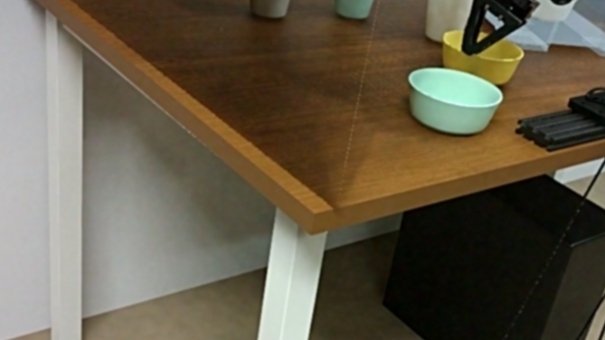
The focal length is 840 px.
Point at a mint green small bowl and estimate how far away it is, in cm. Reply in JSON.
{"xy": [446, 91], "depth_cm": 111.4}
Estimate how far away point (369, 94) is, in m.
1.116
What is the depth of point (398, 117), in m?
1.067
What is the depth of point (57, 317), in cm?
162.7
